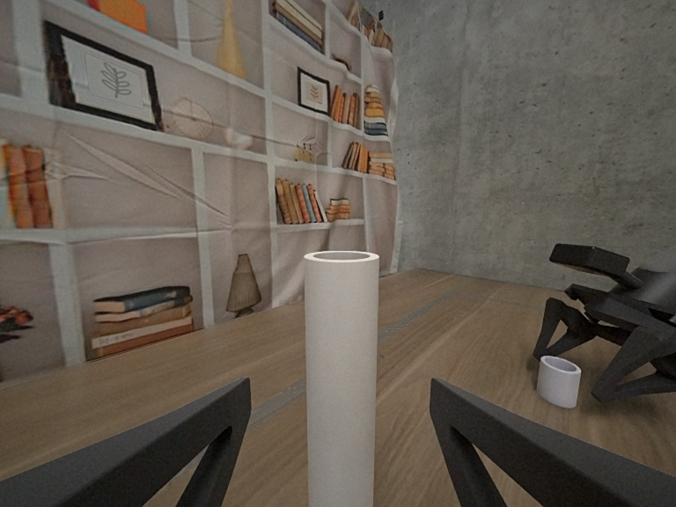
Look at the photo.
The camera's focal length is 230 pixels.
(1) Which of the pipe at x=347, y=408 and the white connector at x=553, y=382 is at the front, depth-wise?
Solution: the pipe
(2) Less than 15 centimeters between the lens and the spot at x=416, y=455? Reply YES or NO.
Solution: NO
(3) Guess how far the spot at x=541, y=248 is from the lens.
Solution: 69.5 centimeters
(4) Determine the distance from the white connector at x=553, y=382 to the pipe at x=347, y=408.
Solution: 31.1 centimeters
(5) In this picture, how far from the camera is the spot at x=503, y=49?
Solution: 71.3 centimeters
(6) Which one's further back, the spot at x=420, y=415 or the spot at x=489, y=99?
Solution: the spot at x=489, y=99
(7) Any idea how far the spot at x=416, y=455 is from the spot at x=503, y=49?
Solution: 105.3 centimeters
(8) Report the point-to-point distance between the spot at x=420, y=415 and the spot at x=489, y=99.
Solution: 93.2 centimeters
